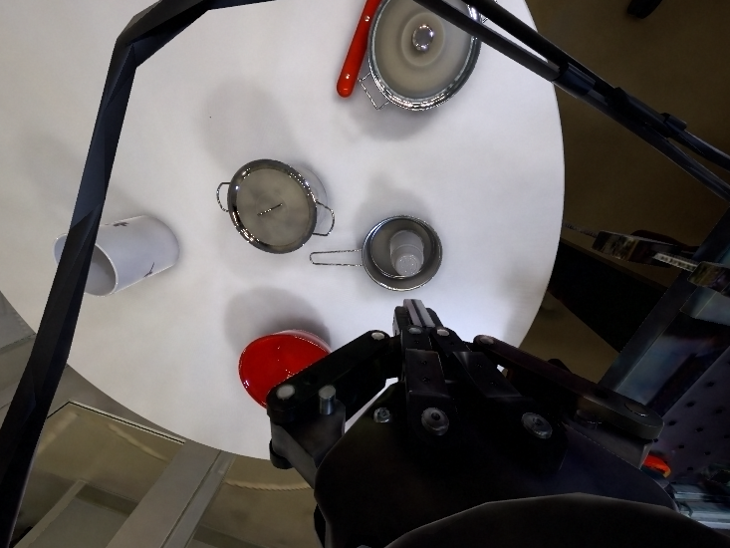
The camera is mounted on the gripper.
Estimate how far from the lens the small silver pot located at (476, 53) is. around 23.4 cm
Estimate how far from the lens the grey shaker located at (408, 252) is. around 28.0 cm
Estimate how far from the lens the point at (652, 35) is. around 77.4 cm
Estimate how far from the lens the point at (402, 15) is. around 22.1 cm
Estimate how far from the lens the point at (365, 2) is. around 25.7 cm
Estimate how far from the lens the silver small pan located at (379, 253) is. around 35.7 cm
